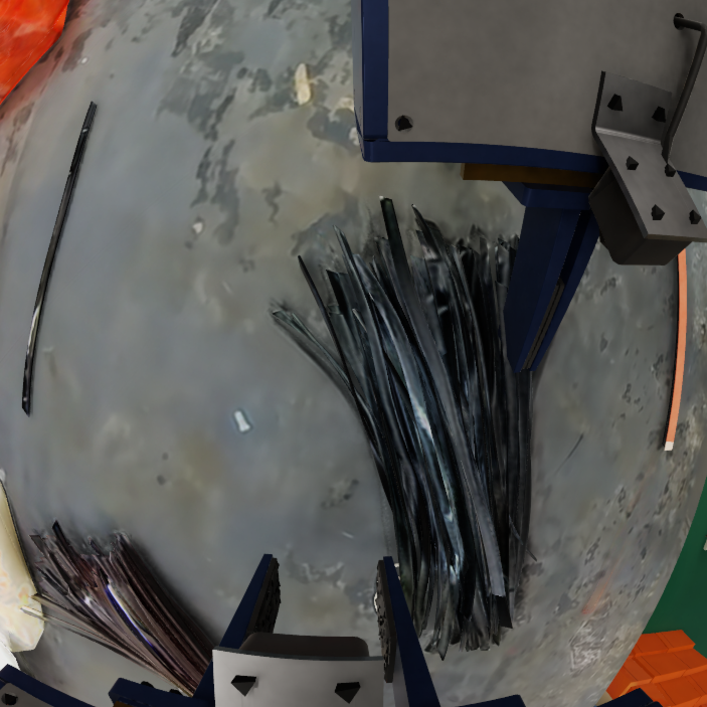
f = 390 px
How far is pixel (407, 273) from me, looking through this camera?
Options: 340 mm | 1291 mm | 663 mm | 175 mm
175 mm
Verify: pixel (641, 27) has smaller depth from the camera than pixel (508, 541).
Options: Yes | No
Yes
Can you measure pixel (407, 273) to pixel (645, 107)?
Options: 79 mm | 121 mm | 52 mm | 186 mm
121 mm
